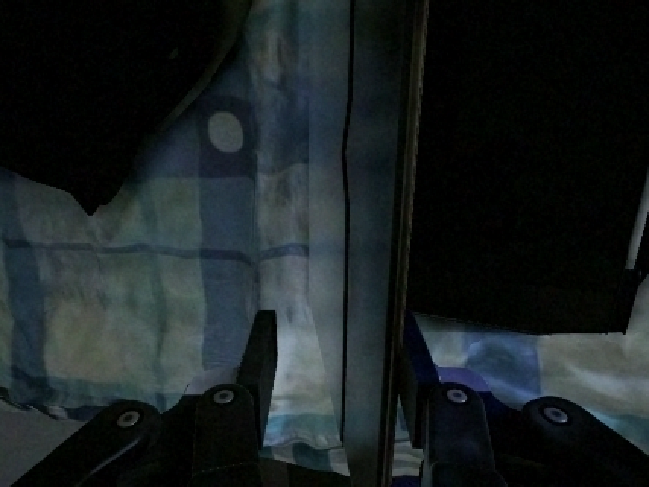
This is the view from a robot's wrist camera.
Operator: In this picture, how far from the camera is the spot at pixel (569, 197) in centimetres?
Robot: 26.8 cm
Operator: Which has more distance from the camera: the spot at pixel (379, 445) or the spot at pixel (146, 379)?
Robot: The spot at pixel (146, 379)
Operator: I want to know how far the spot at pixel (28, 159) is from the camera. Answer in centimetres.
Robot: 37.1 cm
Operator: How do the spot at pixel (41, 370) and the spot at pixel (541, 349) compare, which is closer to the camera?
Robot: The spot at pixel (541, 349)
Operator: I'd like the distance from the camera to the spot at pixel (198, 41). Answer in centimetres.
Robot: 28.7 cm
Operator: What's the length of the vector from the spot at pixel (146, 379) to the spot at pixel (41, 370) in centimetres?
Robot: 16.0 cm
